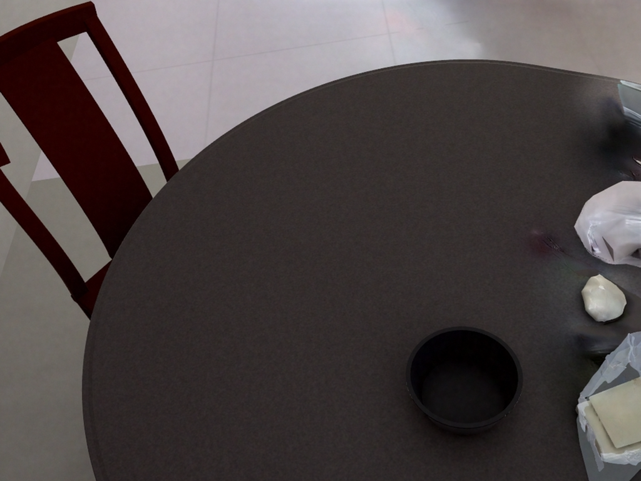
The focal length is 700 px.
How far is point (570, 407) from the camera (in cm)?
105.5
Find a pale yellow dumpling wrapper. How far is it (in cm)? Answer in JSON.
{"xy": [606, 446], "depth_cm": 99.3}
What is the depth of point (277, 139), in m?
1.566
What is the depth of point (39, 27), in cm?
157.4
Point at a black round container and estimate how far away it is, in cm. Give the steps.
Position in the image: (472, 372)
Opposite edges: (425, 338), (503, 417)
Size in the image = √((503 − 425)² + (417 − 338)²) = 111 px
True size ≈ 17.0 cm
Depth = focal length × true size ÷ size in the image = 700 × 17.0 ÷ 111 = 107.2 cm
